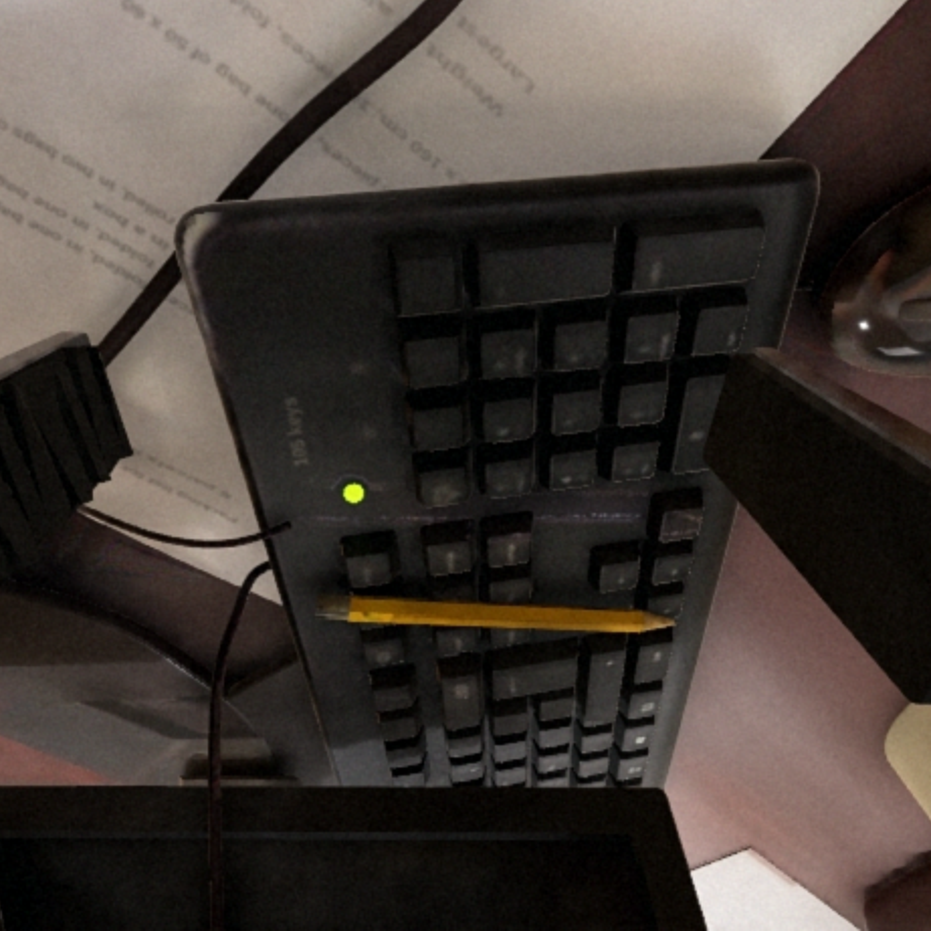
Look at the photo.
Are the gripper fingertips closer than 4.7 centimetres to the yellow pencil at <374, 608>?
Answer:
No
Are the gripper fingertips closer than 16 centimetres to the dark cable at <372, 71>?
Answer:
Yes
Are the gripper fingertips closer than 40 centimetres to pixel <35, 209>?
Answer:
Yes
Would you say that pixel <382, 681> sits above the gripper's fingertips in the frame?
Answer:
No
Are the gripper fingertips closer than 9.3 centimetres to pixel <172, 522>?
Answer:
No
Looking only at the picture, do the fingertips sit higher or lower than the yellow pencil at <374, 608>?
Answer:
Higher
